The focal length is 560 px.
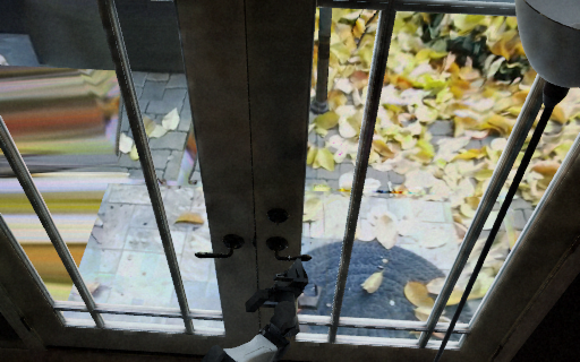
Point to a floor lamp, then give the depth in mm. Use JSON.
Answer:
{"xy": [551, 23], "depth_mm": 818}

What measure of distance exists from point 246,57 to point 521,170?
618mm

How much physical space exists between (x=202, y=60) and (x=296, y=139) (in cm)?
30.2

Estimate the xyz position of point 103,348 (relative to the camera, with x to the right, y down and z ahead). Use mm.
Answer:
(-786, 709, 2378)

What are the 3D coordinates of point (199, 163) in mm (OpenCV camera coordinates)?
(-230, -45, 1444)

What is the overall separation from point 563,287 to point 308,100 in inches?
42.98

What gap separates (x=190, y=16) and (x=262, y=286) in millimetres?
1050

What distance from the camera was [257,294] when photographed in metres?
1.468

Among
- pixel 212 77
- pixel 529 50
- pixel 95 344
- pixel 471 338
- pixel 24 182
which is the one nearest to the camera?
pixel 529 50

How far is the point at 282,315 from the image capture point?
55.89 inches

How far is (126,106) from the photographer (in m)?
1.308

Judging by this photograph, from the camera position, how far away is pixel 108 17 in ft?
3.684

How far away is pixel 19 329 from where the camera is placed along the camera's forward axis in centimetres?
223.2

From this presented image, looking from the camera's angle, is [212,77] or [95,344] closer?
[212,77]

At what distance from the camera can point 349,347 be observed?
223.3 cm

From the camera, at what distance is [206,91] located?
1254 millimetres

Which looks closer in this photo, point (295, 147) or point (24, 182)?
point (295, 147)

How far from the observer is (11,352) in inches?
93.94
